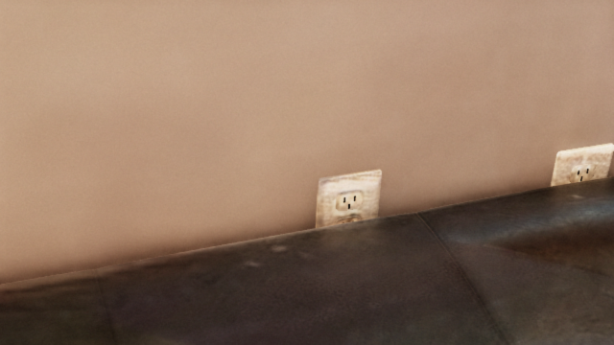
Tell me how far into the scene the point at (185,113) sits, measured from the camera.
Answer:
approx. 1.26 meters
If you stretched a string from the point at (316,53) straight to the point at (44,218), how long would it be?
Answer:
approx. 0.35 meters
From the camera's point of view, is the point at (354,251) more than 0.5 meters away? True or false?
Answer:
true
